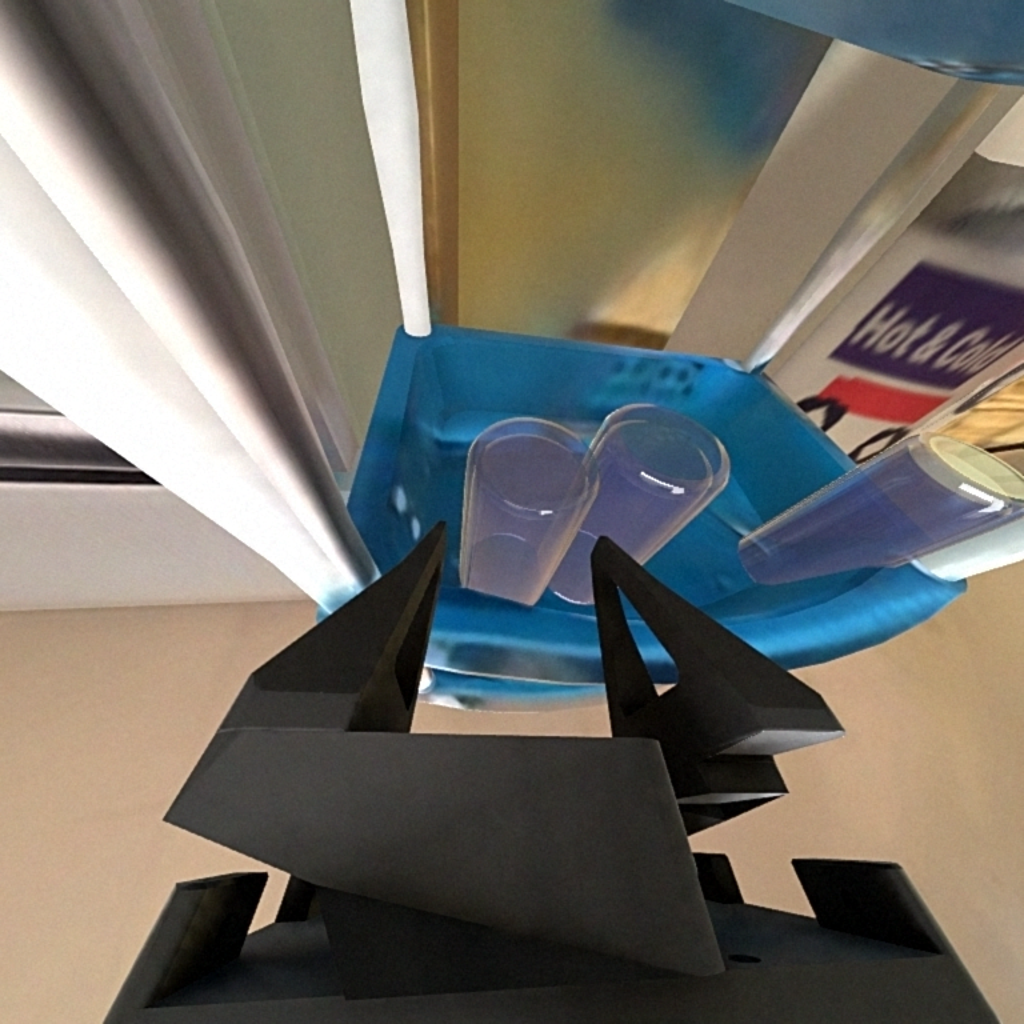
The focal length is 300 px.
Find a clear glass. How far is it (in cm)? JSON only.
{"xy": [554, 486], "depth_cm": 12.6}
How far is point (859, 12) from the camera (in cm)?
13.3
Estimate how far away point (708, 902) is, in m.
0.070
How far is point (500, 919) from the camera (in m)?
0.035
